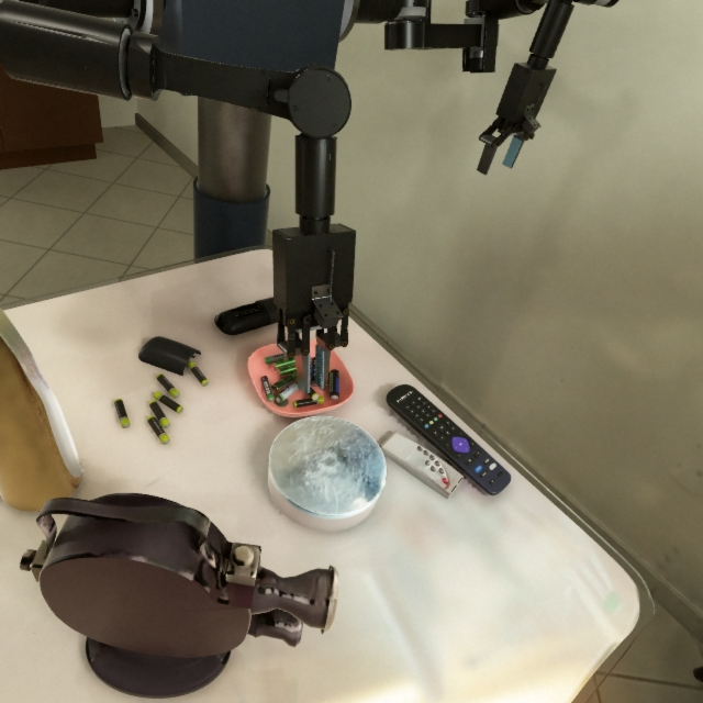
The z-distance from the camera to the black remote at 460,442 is 71.7 cm.
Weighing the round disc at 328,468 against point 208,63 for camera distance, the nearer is point 208,63.
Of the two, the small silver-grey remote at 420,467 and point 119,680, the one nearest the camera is point 119,680.
